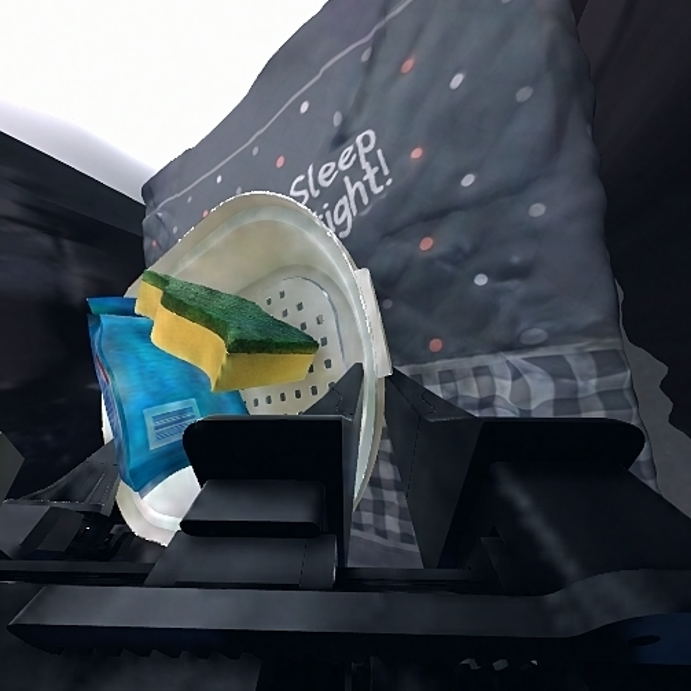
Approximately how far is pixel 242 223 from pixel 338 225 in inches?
3.12

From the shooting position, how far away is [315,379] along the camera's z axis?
15.4 cm

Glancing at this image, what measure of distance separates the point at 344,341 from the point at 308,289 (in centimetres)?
5.1

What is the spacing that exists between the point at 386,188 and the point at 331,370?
14.9cm

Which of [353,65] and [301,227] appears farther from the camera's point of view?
[353,65]

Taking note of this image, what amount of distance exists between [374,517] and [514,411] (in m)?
0.131

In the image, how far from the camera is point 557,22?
121 mm

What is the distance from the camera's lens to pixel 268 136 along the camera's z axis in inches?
9.10

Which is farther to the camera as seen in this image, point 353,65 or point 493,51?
point 353,65

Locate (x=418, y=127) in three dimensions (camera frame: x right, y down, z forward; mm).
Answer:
(55, -163, 158)

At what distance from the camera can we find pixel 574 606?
23 millimetres

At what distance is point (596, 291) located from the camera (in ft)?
0.372

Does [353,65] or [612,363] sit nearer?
[612,363]

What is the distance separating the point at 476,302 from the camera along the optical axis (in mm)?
137

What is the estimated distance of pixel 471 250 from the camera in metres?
0.140

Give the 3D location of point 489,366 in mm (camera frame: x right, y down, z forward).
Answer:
(93, 13, 135)

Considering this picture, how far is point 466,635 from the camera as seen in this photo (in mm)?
23
